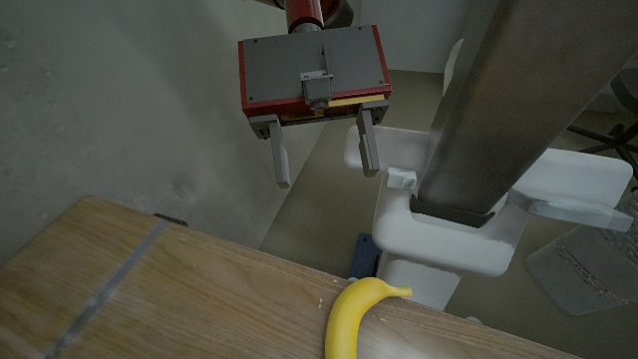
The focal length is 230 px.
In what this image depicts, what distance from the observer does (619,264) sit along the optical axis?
2.569 feet

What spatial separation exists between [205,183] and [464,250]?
0.796 metres

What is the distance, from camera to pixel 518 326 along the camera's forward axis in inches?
38.94

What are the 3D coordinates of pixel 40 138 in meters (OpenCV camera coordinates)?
(-0.494, -0.073, 0.406)

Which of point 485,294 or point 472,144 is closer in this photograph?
point 472,144

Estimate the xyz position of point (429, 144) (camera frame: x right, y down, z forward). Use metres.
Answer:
(0.231, -0.074, 0.481)

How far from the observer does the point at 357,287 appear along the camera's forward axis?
11.83 inches

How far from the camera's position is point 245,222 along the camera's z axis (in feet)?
3.633

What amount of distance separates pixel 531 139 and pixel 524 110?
0.177ft

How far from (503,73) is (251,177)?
0.962 meters

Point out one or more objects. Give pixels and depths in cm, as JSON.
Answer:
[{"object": "banana", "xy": [340, 325], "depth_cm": 27.0}]

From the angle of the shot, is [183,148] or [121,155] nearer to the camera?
[121,155]

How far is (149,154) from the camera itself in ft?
1.947

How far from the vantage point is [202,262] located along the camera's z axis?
0.369 m

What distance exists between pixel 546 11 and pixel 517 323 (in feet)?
4.171

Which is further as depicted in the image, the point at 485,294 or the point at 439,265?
the point at 485,294

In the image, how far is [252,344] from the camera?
0.294 m

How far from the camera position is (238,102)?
87.2 cm
